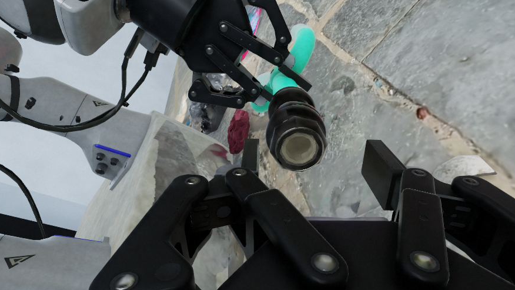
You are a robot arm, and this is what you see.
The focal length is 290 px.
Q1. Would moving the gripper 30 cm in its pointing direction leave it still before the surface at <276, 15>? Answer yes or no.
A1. No

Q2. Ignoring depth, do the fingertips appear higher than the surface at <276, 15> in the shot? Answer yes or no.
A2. No

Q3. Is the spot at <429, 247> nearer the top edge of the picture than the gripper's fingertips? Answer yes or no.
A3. No

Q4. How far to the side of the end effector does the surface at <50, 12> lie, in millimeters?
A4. Left 230 mm

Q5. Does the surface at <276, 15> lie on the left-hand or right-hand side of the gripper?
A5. Left

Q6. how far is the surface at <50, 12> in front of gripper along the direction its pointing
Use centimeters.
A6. ~16.0 cm

